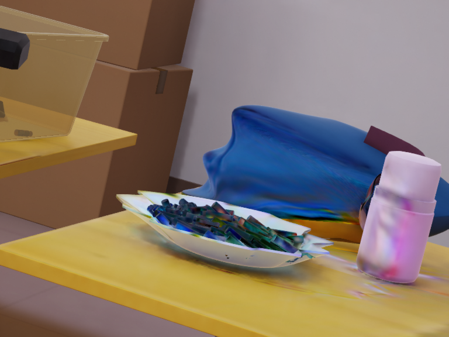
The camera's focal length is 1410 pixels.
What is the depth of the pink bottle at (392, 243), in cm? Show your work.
True span ≈ 7.4 cm
Edge pixels: (383, 279), (402, 209)
Span in the image = √((402 - 383)² + (279 - 209)²) = 73 px
Distance = focal length × true span / span in the image = 1410 × 7.4 / 73 = 142.9 cm
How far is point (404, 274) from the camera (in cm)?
141.1
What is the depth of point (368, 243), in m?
1.418
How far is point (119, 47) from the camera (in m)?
3.376
